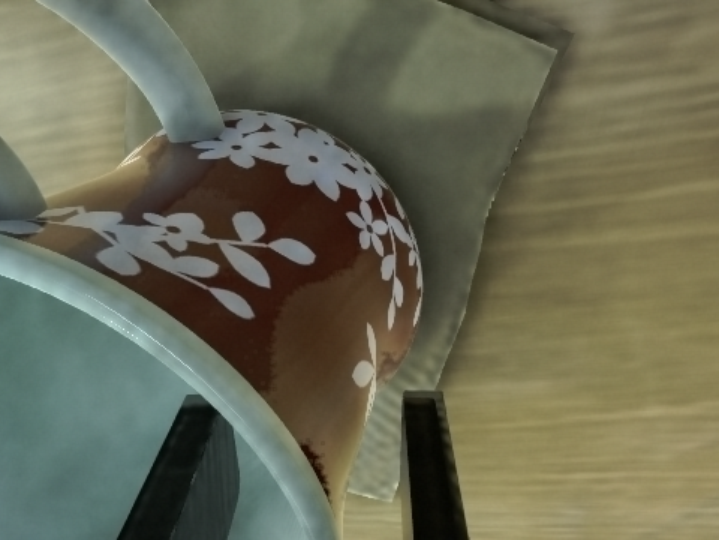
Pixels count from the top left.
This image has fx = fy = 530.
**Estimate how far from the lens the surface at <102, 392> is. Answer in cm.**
13.6 centimeters.

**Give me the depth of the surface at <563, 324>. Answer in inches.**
6.1 inches.

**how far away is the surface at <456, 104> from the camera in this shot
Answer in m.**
0.131 meters.

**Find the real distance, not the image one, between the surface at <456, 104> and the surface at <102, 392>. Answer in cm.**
11.6 centimeters.

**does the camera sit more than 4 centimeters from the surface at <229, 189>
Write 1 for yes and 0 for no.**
1

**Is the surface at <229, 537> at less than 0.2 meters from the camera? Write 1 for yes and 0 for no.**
1

